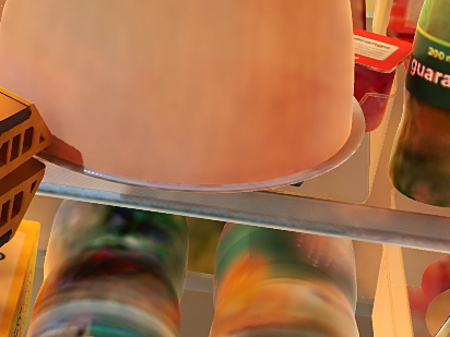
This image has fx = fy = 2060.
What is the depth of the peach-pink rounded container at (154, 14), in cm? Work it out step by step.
True size ≈ 14.7 cm
Edges: (5, 2), (352, 31)
Size in pixels = sqrt((352 - 5)^2 + (31 - 2)^2) = 348 px
Distance = focal length * true size / size in pixels = 2060 * 14.7 / 348 = 87.0 cm
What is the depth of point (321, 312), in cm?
119.0
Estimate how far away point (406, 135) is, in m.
1.054
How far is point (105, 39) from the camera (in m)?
0.830
